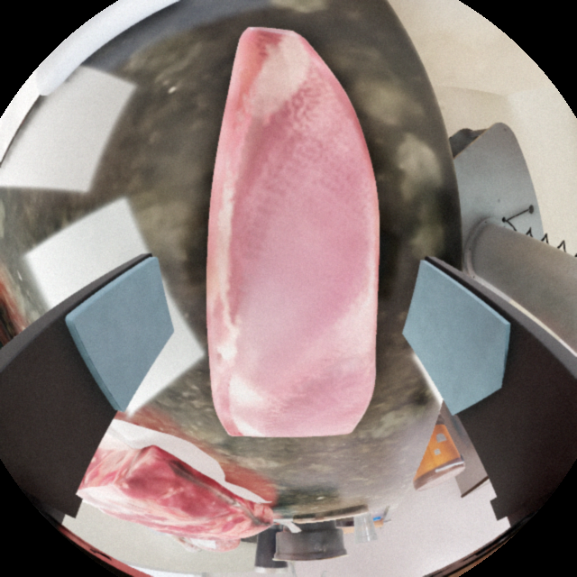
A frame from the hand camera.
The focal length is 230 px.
I need to know if the white wrapping seen at <191, 453> is closer than 60 mm to the camera. No
I wonder if the raw red meat slab seen at <165, 495> is further away from the camera than the clear plastic tumbler seen at <363, 534>. No
Point <479, 204> from point <228, 513>, distance? 765 mm
So how far away from us is point <375, 297> in this picture? 78 mm
